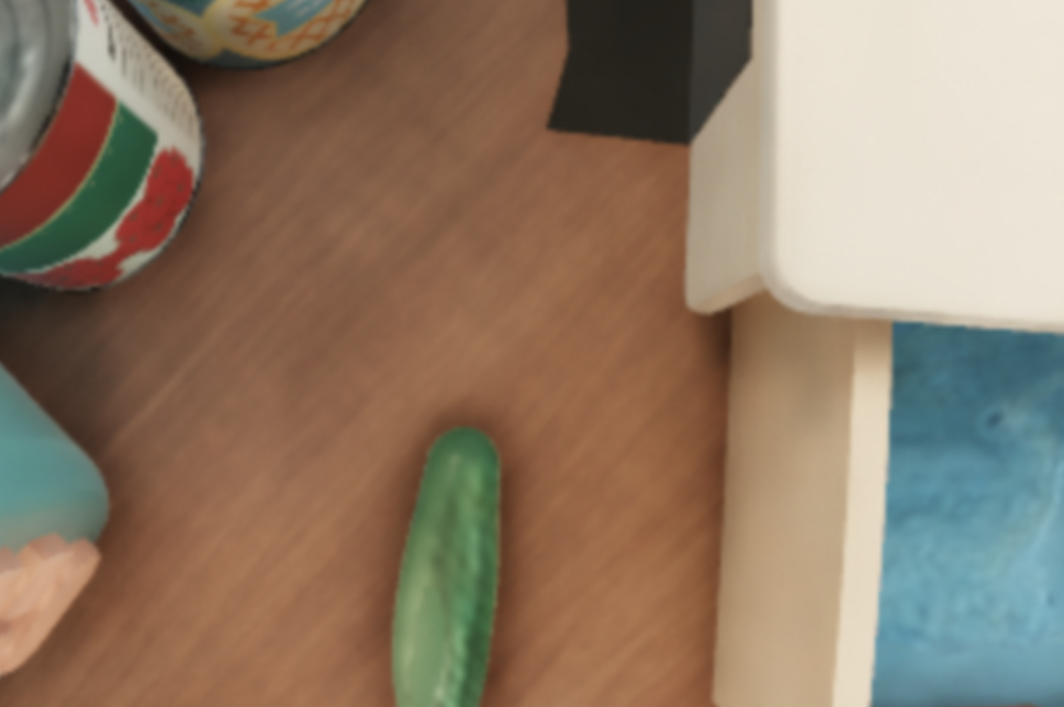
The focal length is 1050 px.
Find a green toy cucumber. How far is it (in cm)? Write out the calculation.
Position in the image: (453, 670)
Opposite edges: (399, 581), (496, 593)
Apparent size = √((496 − 399)² + (593 − 581)²) = 98 px
True size ≈ 2.1 cm
Distance from the camera = focal length × true size / apparent size = 1050 × 2.1 / 98 = 22.5 cm
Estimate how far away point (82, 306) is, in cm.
22.8
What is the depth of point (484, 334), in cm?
23.6
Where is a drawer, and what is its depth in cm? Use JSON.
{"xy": [806, 540], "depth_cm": 17.2}
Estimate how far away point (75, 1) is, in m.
0.153
